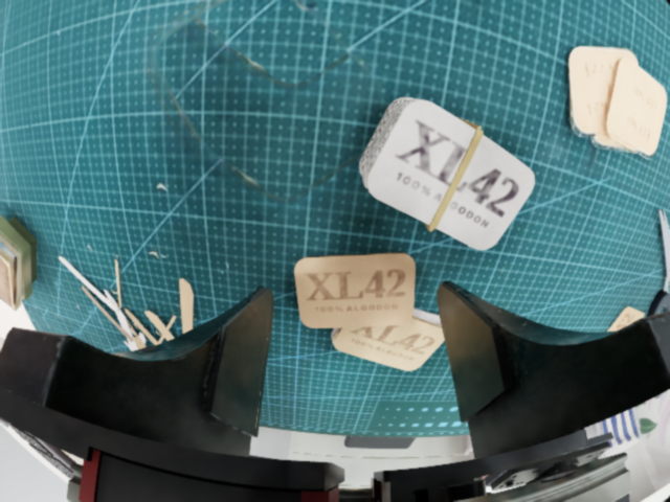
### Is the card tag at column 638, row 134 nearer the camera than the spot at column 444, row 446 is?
yes

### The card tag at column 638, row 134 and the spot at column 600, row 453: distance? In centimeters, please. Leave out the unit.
48.2

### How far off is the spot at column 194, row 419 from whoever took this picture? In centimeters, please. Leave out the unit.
7.2

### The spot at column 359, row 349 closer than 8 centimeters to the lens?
no

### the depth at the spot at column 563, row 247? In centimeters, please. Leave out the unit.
14.7

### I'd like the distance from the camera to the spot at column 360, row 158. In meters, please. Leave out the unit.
0.130

